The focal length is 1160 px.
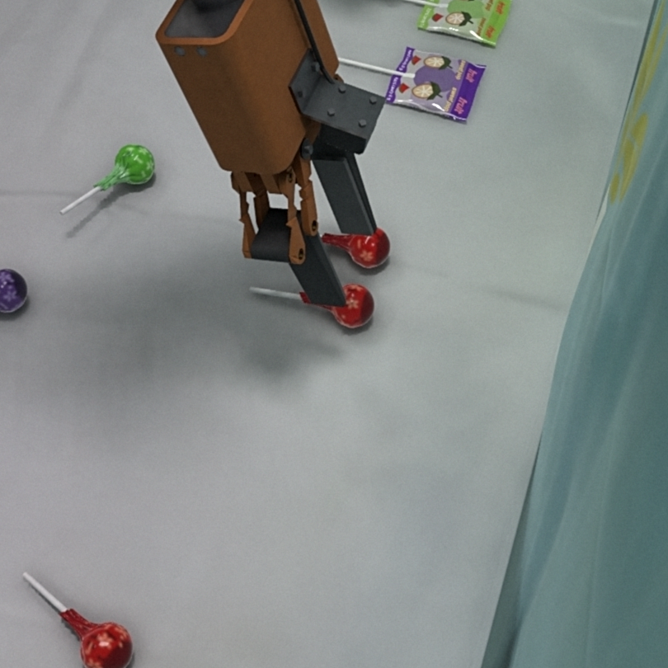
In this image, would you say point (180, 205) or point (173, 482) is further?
point (180, 205)

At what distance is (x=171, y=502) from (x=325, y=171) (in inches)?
7.99

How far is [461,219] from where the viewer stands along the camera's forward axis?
2.480 ft

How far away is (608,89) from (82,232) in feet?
1.248

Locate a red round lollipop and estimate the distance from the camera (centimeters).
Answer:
(115,651), 58.0 centimeters

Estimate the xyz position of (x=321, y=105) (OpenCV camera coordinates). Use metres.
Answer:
(-0.006, -0.110, 0.555)

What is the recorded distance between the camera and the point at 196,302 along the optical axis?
720 mm

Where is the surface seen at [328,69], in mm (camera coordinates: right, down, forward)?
(-3, -132, 576)

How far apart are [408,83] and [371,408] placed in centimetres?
26.0

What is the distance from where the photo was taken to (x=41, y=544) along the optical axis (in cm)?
63.4

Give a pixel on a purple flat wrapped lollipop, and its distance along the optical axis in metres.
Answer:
(441, 89), 0.808 metres

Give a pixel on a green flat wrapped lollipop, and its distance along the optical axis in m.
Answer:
(470, 5), 0.853 m

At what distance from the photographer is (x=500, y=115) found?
80.5cm

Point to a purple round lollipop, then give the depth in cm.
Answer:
(10, 287), 69.6 cm

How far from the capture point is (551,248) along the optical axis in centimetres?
74.4

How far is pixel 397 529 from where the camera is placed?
2.100ft

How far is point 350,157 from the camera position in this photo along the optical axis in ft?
2.080

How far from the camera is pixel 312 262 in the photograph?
61.9 centimetres

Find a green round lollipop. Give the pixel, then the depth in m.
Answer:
(139, 165), 0.750 m

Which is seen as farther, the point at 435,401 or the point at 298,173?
the point at 435,401

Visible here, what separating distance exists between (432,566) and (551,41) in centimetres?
41.7

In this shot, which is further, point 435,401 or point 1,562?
point 435,401
